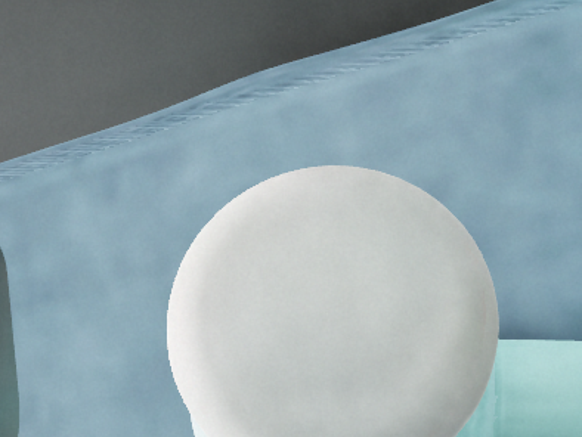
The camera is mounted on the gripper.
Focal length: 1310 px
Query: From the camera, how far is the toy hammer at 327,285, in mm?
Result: 130
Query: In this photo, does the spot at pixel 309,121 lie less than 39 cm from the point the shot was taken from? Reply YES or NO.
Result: YES
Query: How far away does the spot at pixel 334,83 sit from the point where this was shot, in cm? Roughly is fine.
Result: 22
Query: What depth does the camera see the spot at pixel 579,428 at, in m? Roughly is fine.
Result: 0.15
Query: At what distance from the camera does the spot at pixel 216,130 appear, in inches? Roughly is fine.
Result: 9
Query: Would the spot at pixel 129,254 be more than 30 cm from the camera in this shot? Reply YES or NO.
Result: NO
